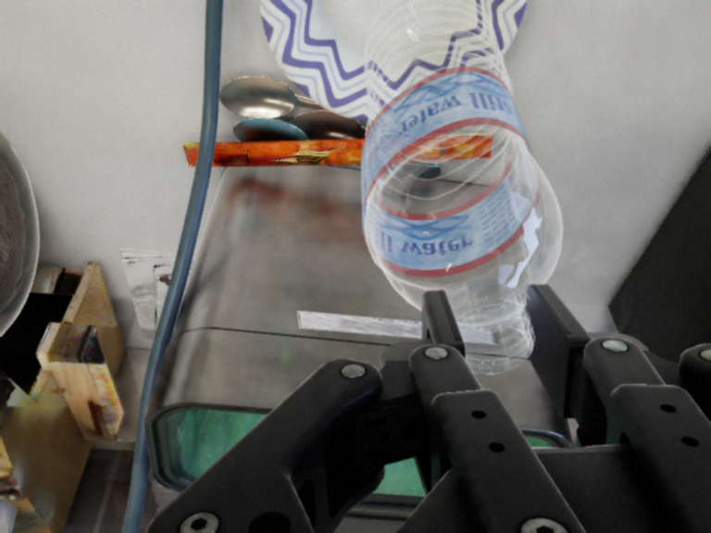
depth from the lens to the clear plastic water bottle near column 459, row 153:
18.1 cm.
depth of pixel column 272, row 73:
40.1 cm.
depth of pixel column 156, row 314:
58.2 cm.
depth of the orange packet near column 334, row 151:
41.0 cm.
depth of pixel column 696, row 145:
44.0 cm.
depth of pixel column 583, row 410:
13.4 cm.
